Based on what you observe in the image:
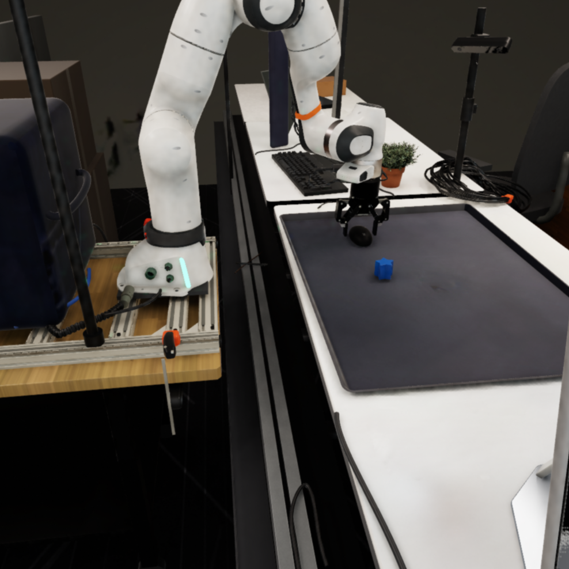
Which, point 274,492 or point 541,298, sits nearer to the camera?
point 274,492

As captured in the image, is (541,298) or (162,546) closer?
(541,298)

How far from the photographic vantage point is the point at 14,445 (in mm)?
1527

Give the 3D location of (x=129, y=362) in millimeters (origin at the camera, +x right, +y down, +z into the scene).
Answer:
(-310, 156, 1059)

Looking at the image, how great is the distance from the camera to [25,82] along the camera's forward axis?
2.063 m

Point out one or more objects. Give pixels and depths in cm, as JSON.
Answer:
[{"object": "black computer mouse", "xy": [356, 234], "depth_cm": 144.4}, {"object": "navy panel", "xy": [280, 101], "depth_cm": 216.6}, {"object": "desk cable", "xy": [363, 485], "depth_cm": 75.3}, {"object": "cable coil", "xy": [499, 186], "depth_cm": 191.1}, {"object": "potted plant", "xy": [392, 159], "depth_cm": 173.7}]

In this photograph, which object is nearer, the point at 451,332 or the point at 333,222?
the point at 451,332

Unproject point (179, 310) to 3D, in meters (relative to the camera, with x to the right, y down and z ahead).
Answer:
(-0.232, 0.057, 1.169)

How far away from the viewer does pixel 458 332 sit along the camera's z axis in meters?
1.088

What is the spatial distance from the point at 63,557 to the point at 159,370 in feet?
2.696

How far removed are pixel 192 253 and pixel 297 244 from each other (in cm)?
35.8

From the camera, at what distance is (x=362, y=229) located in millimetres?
1459

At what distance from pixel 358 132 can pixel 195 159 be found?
1.320ft

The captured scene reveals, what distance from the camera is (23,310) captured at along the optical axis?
1056mm

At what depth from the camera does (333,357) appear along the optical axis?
0.998m

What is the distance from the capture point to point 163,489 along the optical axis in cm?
166.9

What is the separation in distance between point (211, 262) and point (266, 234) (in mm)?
660

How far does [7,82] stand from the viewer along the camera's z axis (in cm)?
205.6
